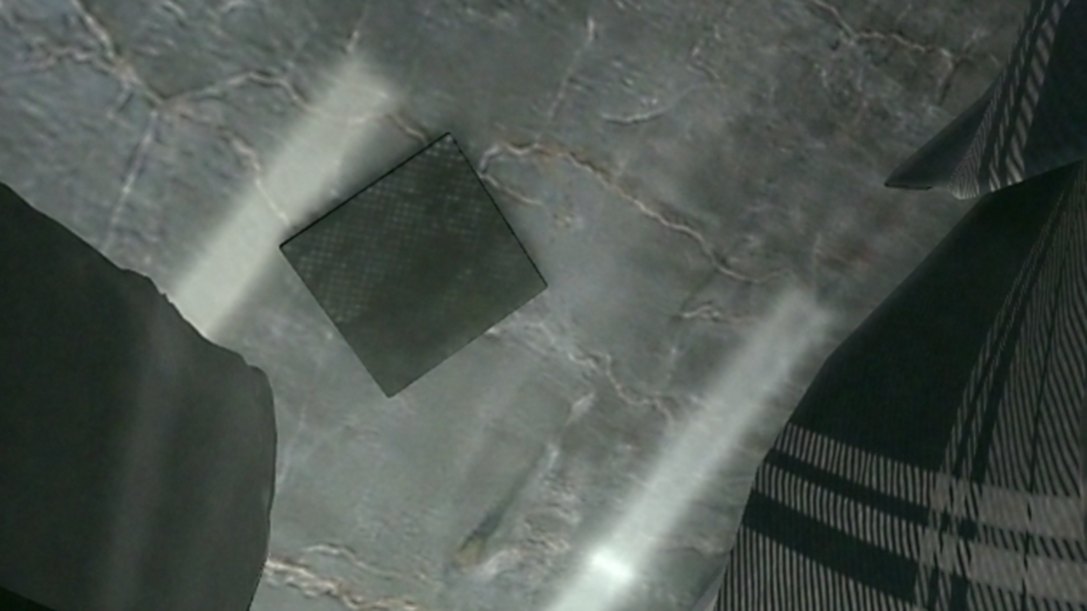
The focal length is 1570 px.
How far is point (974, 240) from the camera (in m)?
0.207
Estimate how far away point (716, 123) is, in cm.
30.3
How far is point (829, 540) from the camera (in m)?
0.179
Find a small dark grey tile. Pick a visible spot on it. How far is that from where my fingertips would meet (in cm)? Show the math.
Where the fingertips would meet: at (672, 339), depth: about 10.8 cm
Small dark grey tile: at (430, 287), depth: about 28.7 cm
Forward = object depth - fingertip depth = 28.7 - 10.8 = 17.9 cm
Right of the fingertips: about -4.1 cm
Down from the fingertips: about 1.0 cm
Distance = sqrt(forward^2 + right^2 + down^2) = sqrt(17.9^2 + (-4.1)^2 + 1.0^2) = 18.4 cm
